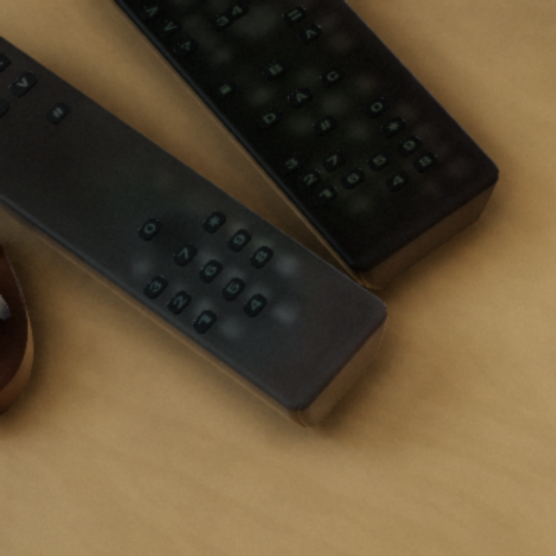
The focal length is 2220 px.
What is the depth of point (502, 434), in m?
0.66
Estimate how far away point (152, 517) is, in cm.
64.3
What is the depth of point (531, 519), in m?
0.65
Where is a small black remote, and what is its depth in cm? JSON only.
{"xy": [154, 262], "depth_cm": 65.0}
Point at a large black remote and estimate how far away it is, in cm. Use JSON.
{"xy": [395, 168], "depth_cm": 67.2}
